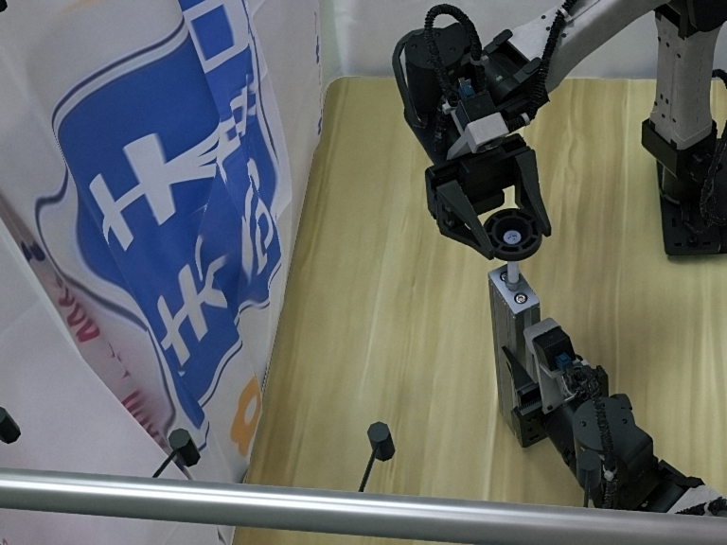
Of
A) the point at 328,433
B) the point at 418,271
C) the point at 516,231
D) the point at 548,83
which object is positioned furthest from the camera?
the point at 418,271

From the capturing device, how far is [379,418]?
1.581 meters

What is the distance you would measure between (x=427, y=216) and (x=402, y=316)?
0.164 meters

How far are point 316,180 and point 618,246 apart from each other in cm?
43.4

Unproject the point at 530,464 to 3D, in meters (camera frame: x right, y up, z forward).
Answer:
(0.197, -0.226, 1.516)

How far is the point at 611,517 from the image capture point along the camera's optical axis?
56.7 cm

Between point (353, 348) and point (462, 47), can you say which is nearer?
point (462, 47)

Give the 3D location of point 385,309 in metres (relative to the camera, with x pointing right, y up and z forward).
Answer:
(0.029, -0.049, 1.672)

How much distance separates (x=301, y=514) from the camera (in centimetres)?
59.1

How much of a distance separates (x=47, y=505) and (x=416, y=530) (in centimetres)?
18.0

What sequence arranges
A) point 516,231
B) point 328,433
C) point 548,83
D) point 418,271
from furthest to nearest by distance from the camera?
point 418,271 > point 328,433 > point 548,83 > point 516,231

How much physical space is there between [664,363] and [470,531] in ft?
3.415

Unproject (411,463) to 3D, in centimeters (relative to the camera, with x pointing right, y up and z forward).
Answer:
(5.7, -22.9, 154.0)

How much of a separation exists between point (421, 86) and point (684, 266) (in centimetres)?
57.0

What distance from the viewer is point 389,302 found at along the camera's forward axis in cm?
167.7

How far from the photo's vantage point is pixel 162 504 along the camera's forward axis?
0.605 meters

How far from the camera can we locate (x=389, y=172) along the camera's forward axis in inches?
70.97

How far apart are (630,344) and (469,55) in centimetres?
52.2

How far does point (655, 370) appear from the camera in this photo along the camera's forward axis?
156.3 cm

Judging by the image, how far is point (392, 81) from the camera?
1.901 metres

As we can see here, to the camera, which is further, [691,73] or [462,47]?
[691,73]

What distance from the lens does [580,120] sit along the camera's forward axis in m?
1.805

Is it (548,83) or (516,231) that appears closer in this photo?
(516,231)
